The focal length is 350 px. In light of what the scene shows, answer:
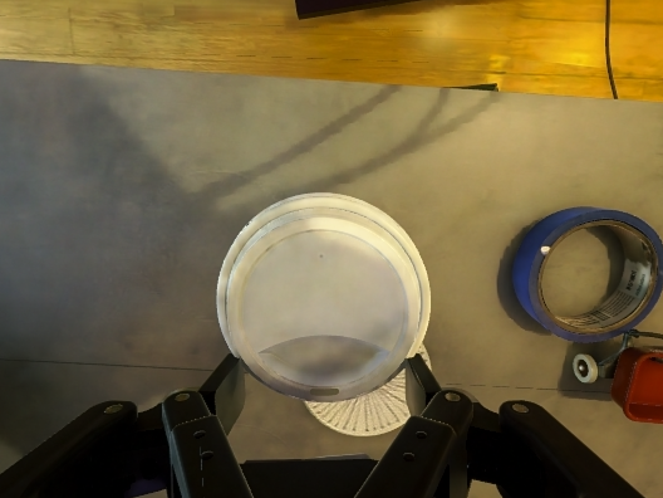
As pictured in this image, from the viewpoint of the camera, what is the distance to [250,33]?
91.8 centimetres

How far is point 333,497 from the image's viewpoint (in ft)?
0.251

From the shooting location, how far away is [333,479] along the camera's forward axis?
82 millimetres

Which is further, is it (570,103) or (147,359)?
(147,359)

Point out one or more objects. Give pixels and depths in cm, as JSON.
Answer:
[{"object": "blue masking tape", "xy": [528, 284], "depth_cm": 24.1}]

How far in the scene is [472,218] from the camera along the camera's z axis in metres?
0.257

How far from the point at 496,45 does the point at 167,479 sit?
1.113 metres

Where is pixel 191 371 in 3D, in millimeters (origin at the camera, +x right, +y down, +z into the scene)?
(-111, 97, 288)

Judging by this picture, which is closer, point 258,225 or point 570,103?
point 258,225

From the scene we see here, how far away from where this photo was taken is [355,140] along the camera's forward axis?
0.809 feet

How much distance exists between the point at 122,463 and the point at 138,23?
1130 millimetres

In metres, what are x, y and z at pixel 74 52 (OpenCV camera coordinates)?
(-0.675, -0.519, 0.938)

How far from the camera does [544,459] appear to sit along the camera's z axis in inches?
3.46

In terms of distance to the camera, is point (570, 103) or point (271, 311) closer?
point (271, 311)

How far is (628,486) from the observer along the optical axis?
75mm

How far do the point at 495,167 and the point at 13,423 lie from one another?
43.1 centimetres

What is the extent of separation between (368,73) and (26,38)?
2.949 feet

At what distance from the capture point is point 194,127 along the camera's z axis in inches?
9.74
